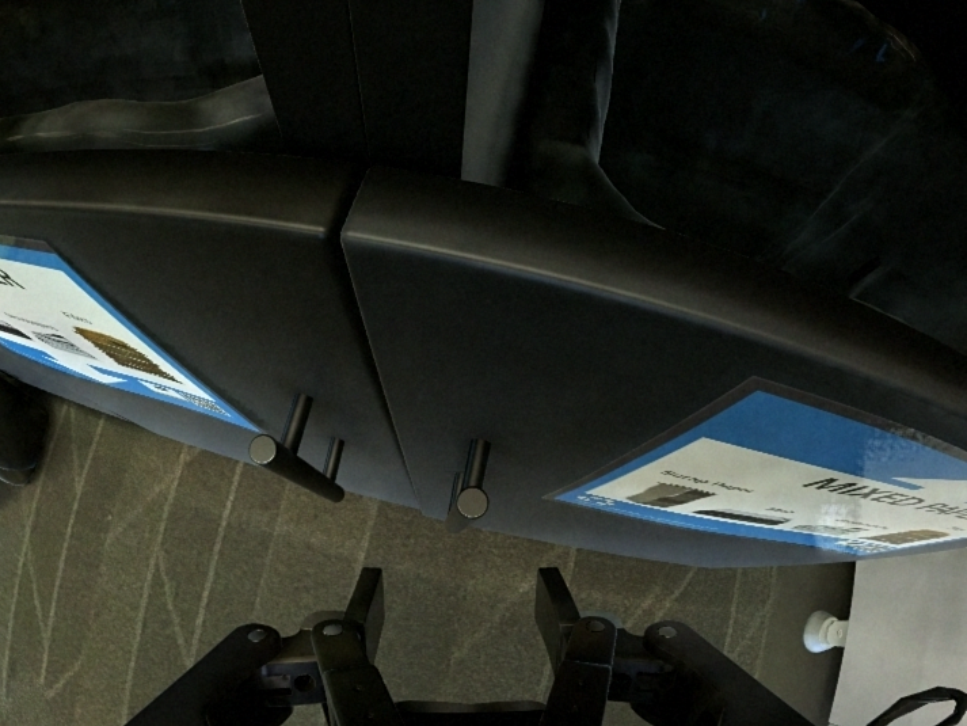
Determine if the end effector, advanced 2.3 cm along its pointing direction, would still be short of pixel 691,467. True or false?
false

gripper pushed 7 cm where it points... still short of pixel 95,371? True or false?
true

left shift needed to align gripper with pixel 871,297? True or false?
false

How far is it, along the gripper's heading, from the fingertips to pixel 871,297?
about 15.9 cm

how far left-right is pixel 691,467 relative to the hand
right: 8.7 cm

What's the horizontal offset of pixel 95,371 from the tool tip in this view?
left: 24.4 cm

